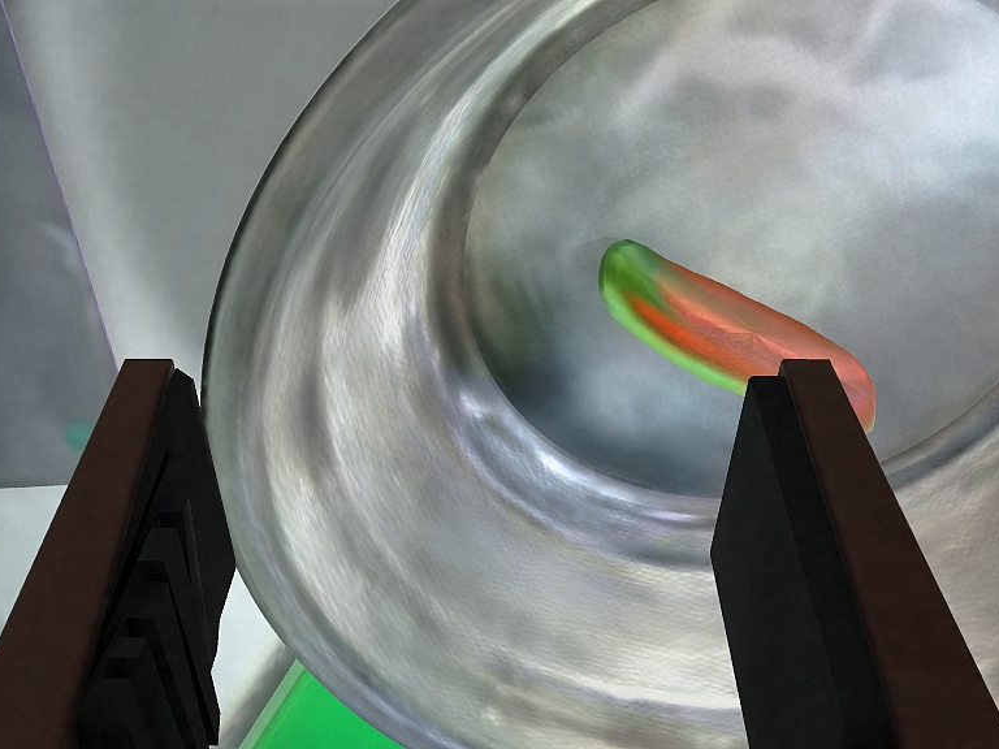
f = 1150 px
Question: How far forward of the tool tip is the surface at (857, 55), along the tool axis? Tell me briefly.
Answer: Something like 13 cm.

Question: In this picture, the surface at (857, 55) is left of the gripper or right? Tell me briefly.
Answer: Right.

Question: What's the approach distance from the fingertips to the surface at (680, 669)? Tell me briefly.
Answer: Around 8 cm to go.

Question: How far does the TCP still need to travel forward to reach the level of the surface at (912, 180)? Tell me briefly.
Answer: 12 cm from the fingertips.

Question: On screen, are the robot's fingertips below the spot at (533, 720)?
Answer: No.

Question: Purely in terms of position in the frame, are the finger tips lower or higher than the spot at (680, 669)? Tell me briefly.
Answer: In the frame, the finger tips appear higher than the spot at (680, 669).

